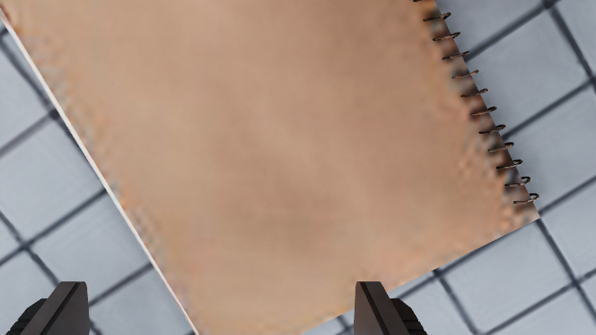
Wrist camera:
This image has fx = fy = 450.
Prompt: Align with the brown spiral notebook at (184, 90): left or right?
Response: Left

Prompt: Does reaching the surface at (21, 22) mean moving the hand left or right?
Response: Left

Prompt: Along the line the hand is pointing, how far ahead of the fingertips does the brown spiral notebook lie, in cm?
Response: 3.9 centimeters

Prompt: From the tips of the fingers, how far forward along the approach axis is the surface at (21, 22), in cm?
Response: 3.9 centimeters

